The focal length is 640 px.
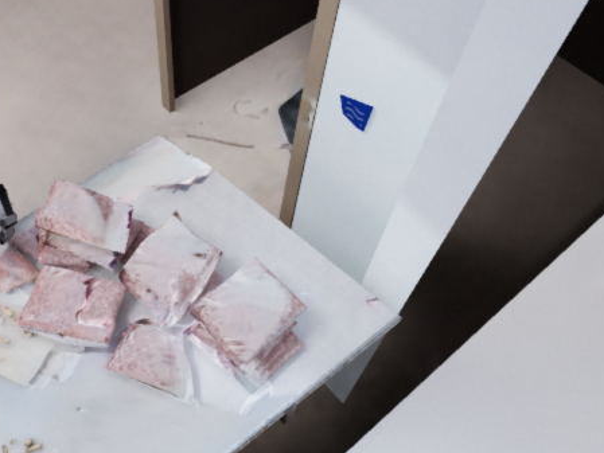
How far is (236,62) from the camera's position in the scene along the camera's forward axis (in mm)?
3216

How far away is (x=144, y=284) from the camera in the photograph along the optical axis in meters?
1.528

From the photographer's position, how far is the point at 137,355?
1495mm

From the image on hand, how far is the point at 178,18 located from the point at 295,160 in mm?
863

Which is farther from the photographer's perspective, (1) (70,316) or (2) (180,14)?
(2) (180,14)

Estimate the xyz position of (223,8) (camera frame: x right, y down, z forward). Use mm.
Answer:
(-353, -974, 2869)

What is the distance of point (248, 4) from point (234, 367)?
200.0 cm

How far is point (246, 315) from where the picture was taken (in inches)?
58.12

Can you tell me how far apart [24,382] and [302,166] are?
127.9 cm

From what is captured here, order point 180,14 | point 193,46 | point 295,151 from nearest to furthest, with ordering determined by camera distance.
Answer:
point 295,151
point 180,14
point 193,46

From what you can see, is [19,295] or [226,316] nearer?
[226,316]

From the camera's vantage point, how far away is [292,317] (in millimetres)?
1502

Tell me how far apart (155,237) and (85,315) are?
25.4 centimetres

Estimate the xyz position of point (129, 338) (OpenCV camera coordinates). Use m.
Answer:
(-0.420, 0.272, 1.522)

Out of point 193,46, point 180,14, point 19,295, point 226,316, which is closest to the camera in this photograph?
point 226,316

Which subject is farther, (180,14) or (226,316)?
(180,14)

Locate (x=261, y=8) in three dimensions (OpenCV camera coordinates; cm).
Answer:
(-19.8, -103.5, 307.2)

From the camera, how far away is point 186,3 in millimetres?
2667

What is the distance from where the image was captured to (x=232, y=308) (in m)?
1.479

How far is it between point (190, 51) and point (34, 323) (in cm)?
176.2

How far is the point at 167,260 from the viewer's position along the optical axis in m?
1.535

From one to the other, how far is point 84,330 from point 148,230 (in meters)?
0.348

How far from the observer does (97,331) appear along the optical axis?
4.860 feet
